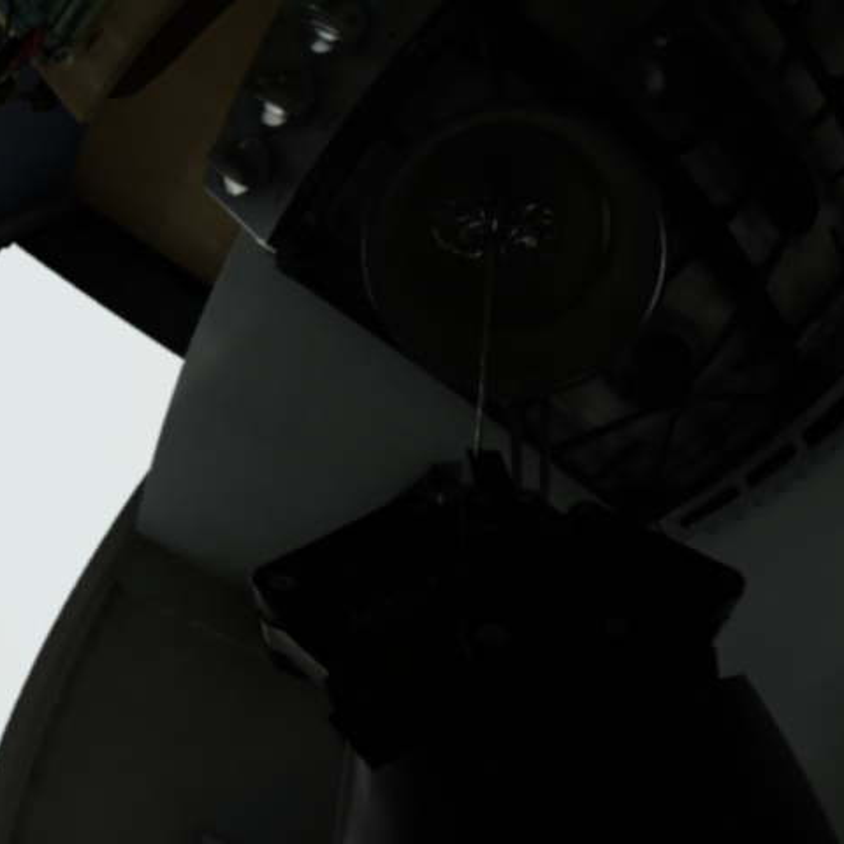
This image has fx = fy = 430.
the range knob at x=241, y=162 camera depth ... 0.279 meters
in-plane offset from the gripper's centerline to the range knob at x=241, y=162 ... 0.166 meters left, 0.176 meters up
